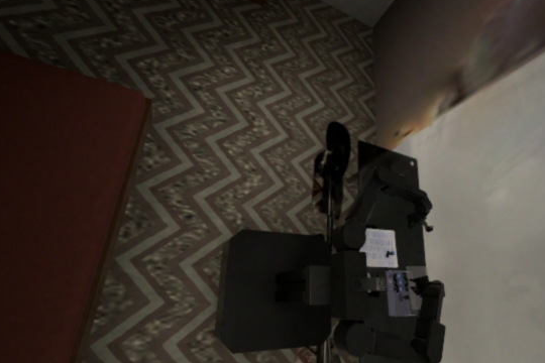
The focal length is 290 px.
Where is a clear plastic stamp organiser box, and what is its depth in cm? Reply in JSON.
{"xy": [401, 309], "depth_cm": 158.2}
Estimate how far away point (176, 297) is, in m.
1.54
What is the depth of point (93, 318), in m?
1.27
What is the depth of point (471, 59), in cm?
181.9
